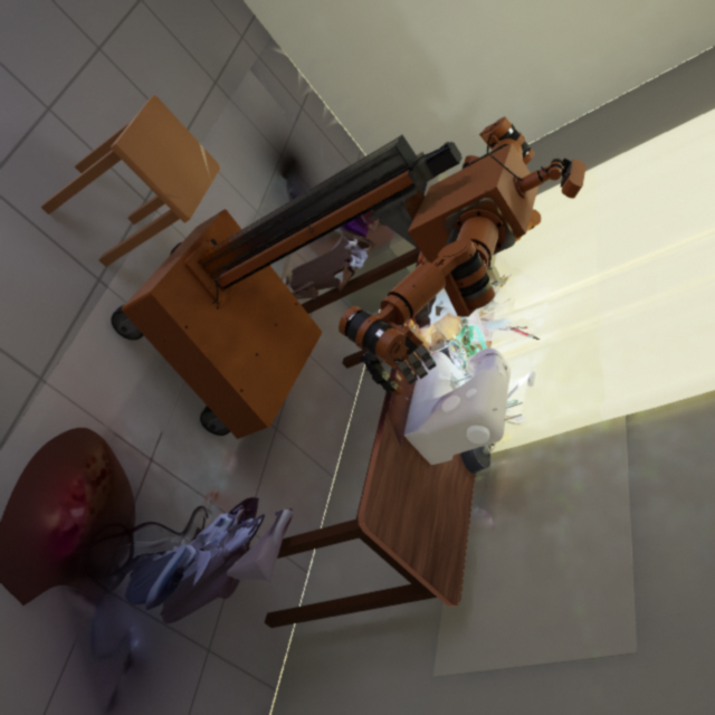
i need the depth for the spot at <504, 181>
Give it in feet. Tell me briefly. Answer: 7.0 ft or so.
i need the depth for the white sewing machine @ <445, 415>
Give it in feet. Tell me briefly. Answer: 7.9 ft or so.
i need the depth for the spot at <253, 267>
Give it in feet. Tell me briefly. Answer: 8.5 ft or so.
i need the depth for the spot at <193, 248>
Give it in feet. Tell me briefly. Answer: 8.9 ft or so.
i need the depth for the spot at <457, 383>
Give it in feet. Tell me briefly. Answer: 8.7 ft or so.
